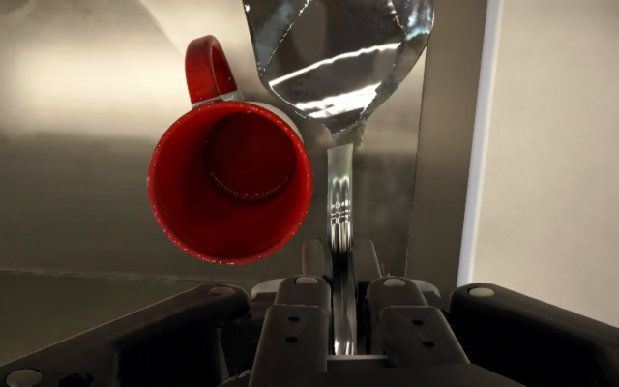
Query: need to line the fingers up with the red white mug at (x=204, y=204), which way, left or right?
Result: Left, no doubt.
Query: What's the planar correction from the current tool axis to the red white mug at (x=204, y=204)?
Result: Move the gripper 7.5 cm to the left and 3.4 cm down.
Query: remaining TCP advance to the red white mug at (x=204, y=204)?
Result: Around 22.2 cm to go.
